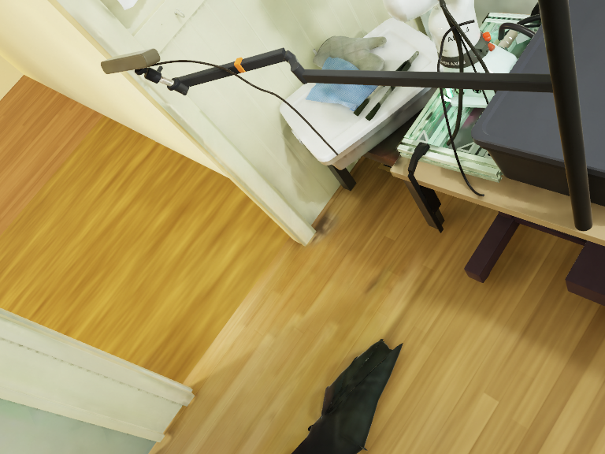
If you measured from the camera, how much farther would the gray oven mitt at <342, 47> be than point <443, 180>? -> Around 0.68m.
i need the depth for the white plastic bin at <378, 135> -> Around 1.85m.
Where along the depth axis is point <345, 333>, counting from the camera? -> Around 2.09m.
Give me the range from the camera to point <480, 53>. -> Around 1.26m.
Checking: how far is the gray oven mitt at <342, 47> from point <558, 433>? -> Around 1.53m.
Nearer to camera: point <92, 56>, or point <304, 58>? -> Point <304, 58>.
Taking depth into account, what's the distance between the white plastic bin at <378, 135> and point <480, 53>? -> Around 0.62m.
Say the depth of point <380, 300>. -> Around 2.09m.
